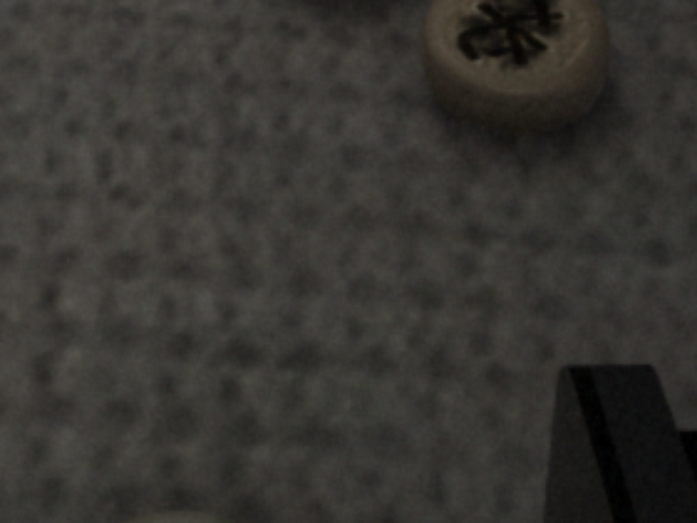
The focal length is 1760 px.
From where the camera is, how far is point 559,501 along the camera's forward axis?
14.2 cm

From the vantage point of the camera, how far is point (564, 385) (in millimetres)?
139

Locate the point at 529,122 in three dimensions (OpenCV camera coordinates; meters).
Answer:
(0.024, -0.019, 0.238)

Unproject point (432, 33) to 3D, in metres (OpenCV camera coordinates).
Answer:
(0.012, -0.031, 0.241)

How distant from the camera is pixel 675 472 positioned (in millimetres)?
127

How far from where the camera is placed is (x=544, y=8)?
24.4 centimetres

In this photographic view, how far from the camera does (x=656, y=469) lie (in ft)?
0.416

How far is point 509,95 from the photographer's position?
0.771 ft

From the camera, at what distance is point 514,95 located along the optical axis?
0.235 meters

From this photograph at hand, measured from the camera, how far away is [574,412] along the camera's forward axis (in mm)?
135

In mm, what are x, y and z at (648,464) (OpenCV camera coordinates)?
(21, 14, 127)

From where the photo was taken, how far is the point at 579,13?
9.61 inches
